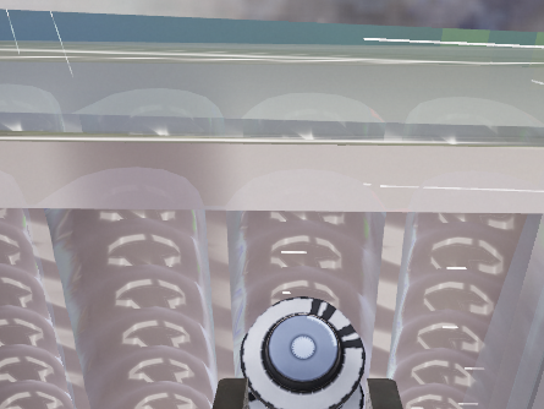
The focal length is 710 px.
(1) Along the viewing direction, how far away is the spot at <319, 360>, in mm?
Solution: Maybe 220 mm.
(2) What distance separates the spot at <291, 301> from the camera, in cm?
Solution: Somewhere near 23.7 cm.
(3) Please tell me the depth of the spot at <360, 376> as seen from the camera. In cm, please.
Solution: 22.4 cm from the camera.
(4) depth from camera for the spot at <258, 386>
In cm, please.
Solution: Estimated at 22.3 cm.
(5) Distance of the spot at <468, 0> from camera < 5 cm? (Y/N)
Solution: Y
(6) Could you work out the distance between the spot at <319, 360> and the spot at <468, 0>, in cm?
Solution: My estimate is 20.7 cm.
